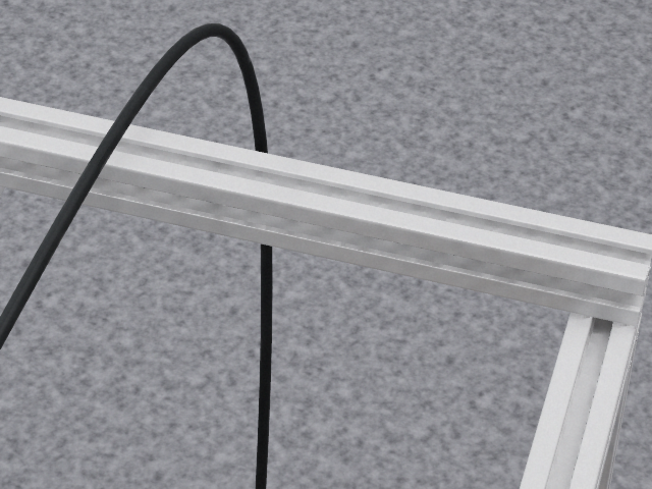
In the actual world, the spot at pixel (76, 263) is how far from the spot at pixel (48, 422)? (Unit: meters) Digits only.
0.15
In the actual world, the spot at pixel (426, 51) is how far from the spot at pixel (362, 306)? (Unit: meters) Digits only.
0.30
In the actual world, the spot at pixel (29, 397) is how far from the spot at pixel (533, 204)? (Unit: meters) Digits only.
0.41
Taking 3 m as the threshold, is the spot at pixel (29, 397) beyond it from the camera? Write 1 for yes and 0 for no.
0
The spot at pixel (362, 306): more than 2 m from the lens or not? Write 1 for yes and 0 for no.
0
How far is the spot at pixel (426, 51) beyond the spot at pixel (484, 385) as seen from the camera? (Unit: meters) Digits only.
0.26
